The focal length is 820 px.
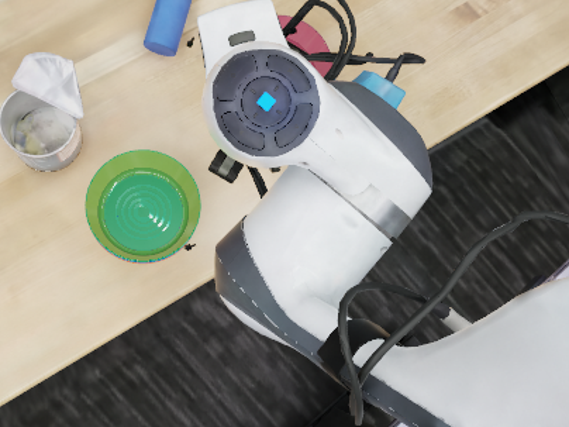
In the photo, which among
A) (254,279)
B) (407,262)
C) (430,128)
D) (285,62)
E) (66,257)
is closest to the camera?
(285,62)

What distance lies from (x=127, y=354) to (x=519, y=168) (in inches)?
41.84

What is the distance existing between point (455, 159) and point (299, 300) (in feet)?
5.206

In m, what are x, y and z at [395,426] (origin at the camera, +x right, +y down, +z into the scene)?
(0.136, 0.261, 1.001)

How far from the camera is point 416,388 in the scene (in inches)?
17.96

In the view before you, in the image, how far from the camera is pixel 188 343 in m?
1.860

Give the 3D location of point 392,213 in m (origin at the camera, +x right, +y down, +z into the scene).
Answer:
(0.074, 0.000, 0.561)

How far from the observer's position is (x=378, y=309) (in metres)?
1.945

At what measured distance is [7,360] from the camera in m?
0.880

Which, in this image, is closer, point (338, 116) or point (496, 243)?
point (338, 116)

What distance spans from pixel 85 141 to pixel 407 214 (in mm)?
475

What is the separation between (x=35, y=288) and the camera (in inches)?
35.20

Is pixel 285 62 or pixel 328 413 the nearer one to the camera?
pixel 285 62

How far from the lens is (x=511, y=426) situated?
417mm

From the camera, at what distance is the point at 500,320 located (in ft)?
1.420

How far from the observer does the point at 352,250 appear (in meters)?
0.558

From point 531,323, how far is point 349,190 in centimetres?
16.9
